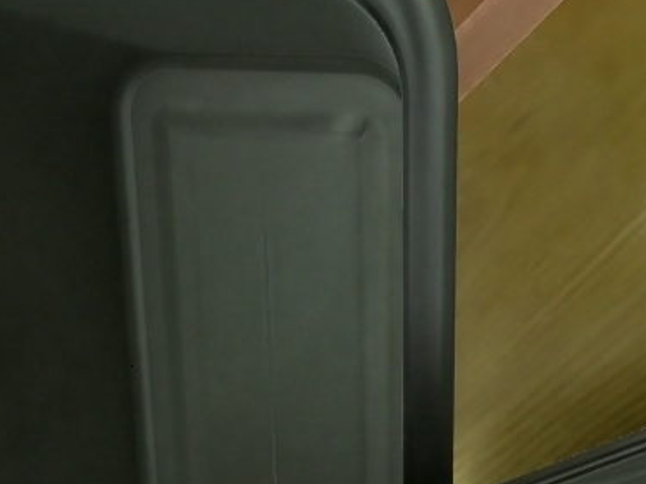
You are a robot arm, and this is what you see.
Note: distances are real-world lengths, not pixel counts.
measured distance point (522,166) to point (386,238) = 227 millimeters
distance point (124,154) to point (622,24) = 245 millimeters
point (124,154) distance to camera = 252 millimeters
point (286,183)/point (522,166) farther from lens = point (522,166)
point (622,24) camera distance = 408 millimeters
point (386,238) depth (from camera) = 227 millimeters
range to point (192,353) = 257 millimeters
